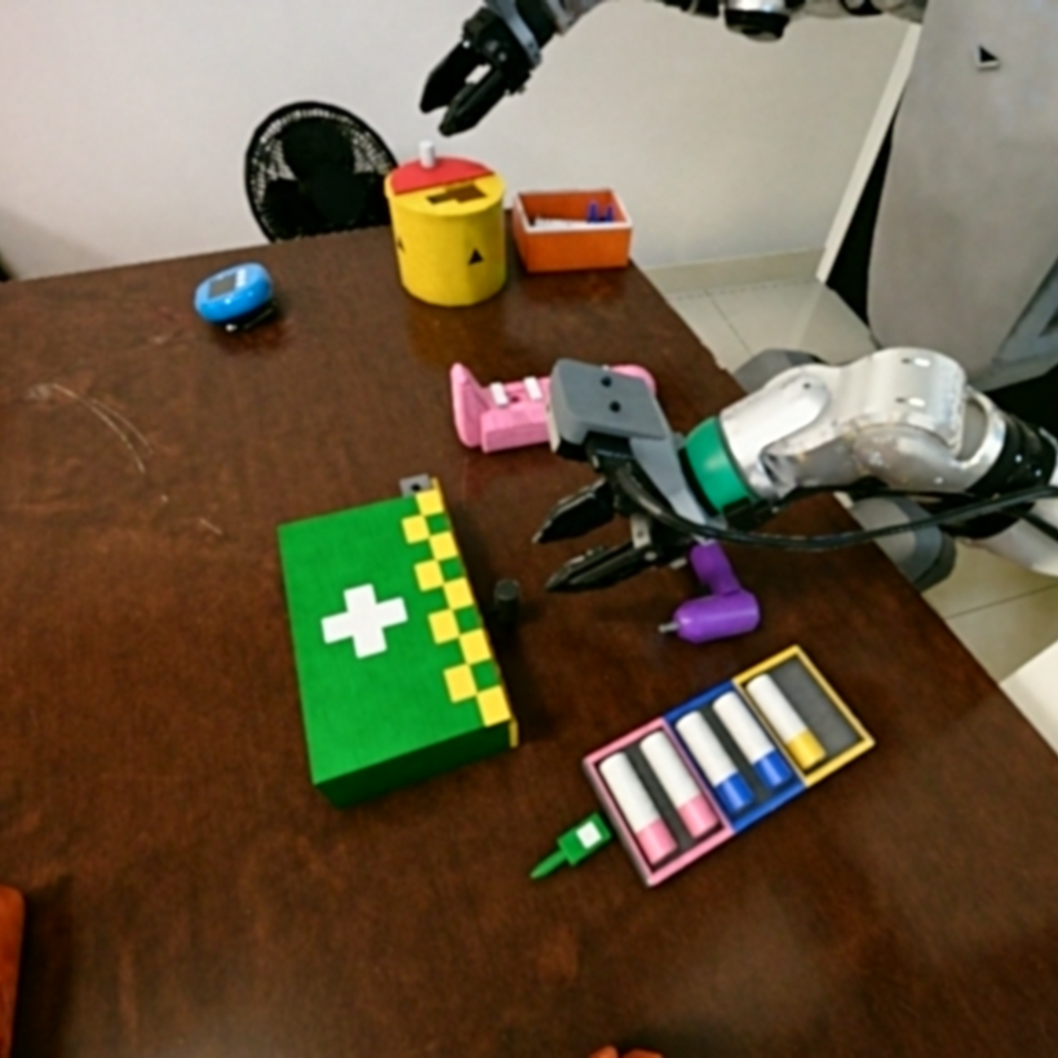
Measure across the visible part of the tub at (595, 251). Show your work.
True size ≈ 14.2 cm
Opposite edges: (514, 231), (632, 224)
Size in the image = √((632 - 514)² + (231 - 224)²) = 118 px
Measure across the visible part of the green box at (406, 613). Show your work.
True size ≈ 18.8 cm
Opposite edges: (390, 500), (430, 778)
Size in the image = √((430 - 390)² + (778 - 500)²) = 281 px
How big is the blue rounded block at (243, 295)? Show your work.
True size ≈ 7.3 cm
Opposite edges: (202, 316), (271, 282)
Size in the image = √((271 - 202)² + (316 - 282)²) = 77 px
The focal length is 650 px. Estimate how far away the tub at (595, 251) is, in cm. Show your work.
Distance from the camera = focal length · true size / size in the image = 650 · 14.2 / 118 = 78.2 cm
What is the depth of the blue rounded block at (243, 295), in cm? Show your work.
Distance from the camera = focal length · true size / size in the image = 650 · 7.3 / 77 = 61.6 cm
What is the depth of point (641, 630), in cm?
48.1
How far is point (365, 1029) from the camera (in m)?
0.330
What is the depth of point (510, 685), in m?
0.447
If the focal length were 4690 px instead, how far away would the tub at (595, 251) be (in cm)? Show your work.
Distance from the camera = focal length · true size / size in the image = 4690 · 14.2 / 118 = 564.4 cm
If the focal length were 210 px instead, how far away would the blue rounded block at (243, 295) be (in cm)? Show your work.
Distance from the camera = focal length · true size / size in the image = 210 · 7.3 / 77 = 19.9 cm
